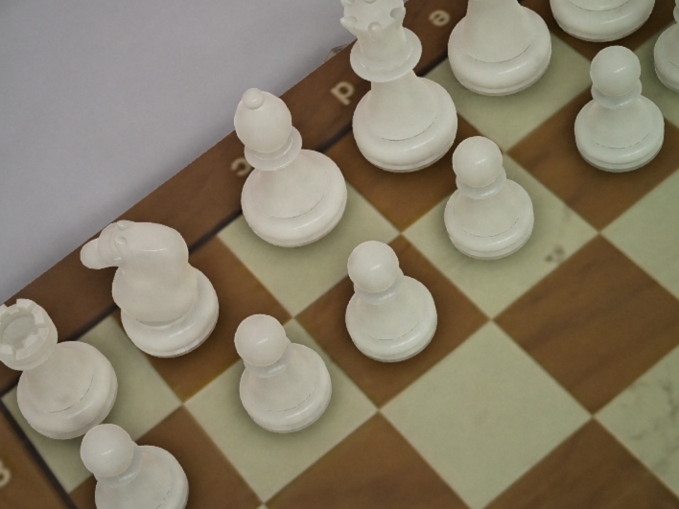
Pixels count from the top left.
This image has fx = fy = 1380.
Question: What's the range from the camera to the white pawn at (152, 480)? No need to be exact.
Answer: 23 centimeters

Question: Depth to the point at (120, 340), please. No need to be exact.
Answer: 26 centimeters

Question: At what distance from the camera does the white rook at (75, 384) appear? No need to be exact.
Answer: 24 centimeters

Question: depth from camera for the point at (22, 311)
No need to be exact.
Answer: 23 centimeters

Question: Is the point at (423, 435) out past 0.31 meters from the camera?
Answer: no

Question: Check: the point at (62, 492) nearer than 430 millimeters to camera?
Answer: yes

